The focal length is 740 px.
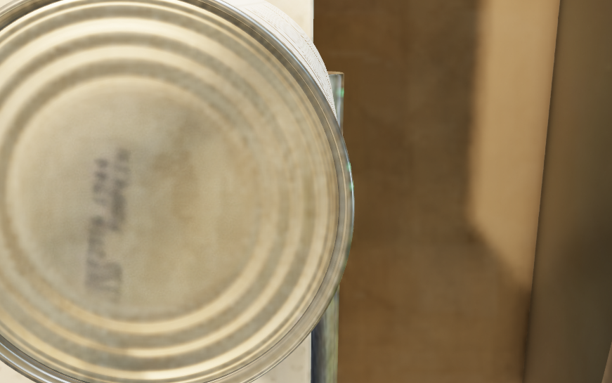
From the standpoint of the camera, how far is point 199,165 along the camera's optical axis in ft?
0.41

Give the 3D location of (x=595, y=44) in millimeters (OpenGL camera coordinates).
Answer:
(235, 119, -609)

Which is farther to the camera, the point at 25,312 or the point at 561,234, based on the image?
the point at 561,234

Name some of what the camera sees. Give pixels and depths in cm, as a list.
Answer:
- food can [133, 283]: 13.2 cm

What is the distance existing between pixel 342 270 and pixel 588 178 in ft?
1.78

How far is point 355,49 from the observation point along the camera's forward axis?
0.71 m

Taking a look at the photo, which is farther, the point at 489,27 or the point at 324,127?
the point at 489,27

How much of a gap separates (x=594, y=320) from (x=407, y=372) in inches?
9.88

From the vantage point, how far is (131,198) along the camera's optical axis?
12.8 centimetres

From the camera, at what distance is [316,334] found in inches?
13.16

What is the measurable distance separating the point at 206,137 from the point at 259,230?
0.060 feet

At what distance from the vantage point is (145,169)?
0.13 metres

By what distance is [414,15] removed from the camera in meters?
0.70

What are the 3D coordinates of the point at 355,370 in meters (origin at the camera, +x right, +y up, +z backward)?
(0.053, -0.193, -0.799)

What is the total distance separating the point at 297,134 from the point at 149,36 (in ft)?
0.09

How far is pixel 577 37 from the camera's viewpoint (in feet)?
2.13

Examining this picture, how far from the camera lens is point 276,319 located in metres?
0.13
